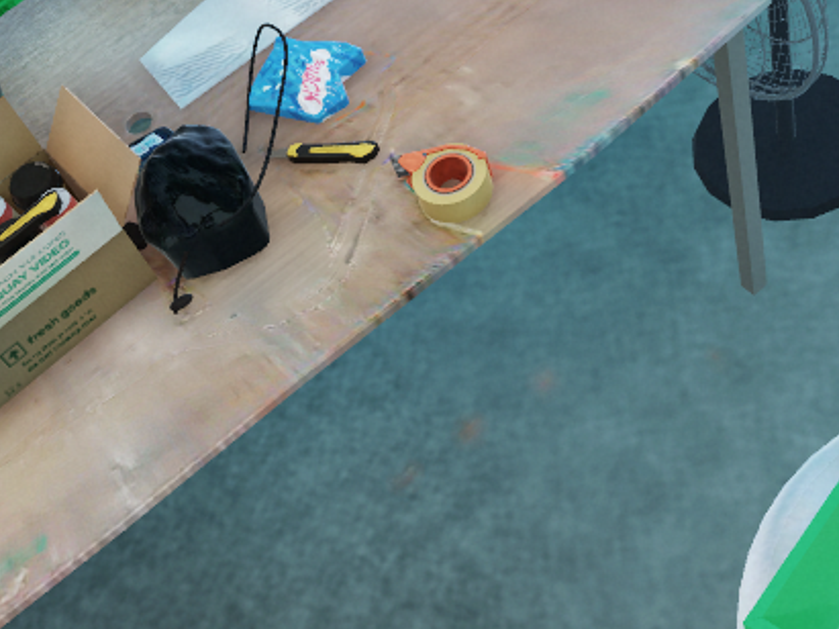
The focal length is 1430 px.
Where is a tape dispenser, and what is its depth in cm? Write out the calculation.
Pixel: (468, 197)
Edges: (414, 192), (491, 173)
Size in the image = √((491 - 414)² + (192 - 173)²) = 79 px
Physical size ≈ 11.9 cm
Depth = focal length · physical size / size in the image = 1430 · 11.9 / 79 = 215.4 cm
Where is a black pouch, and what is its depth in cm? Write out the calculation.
Pixel: (186, 221)
Edges: (155, 147), (226, 269)
Size in the image = √((226 - 155)² + (269 - 147)²) = 141 px
Physical size ≈ 22.6 cm
Depth = focal length · physical size / size in the image = 1430 · 22.6 / 141 = 229.2 cm
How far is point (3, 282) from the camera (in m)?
2.013
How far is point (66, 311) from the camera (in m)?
2.153
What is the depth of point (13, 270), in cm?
201.1
